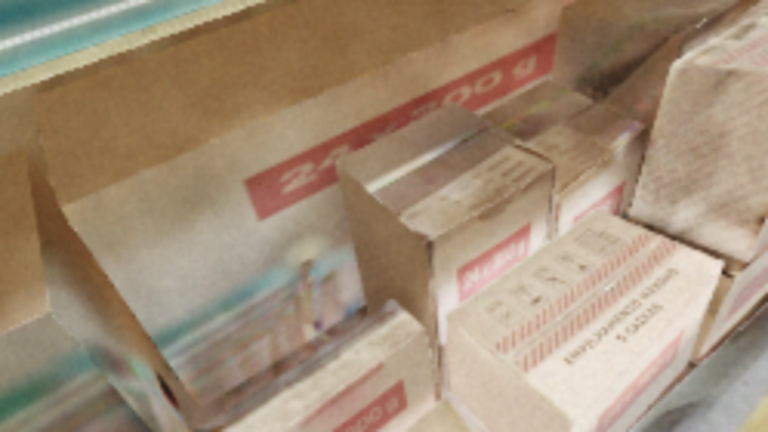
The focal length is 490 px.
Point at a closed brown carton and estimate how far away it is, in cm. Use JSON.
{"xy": [633, 322], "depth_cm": 57.7}
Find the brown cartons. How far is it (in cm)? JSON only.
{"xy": [158, 177], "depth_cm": 57.2}
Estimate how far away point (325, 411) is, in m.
0.601
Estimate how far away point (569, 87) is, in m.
0.821
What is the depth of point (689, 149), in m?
0.597
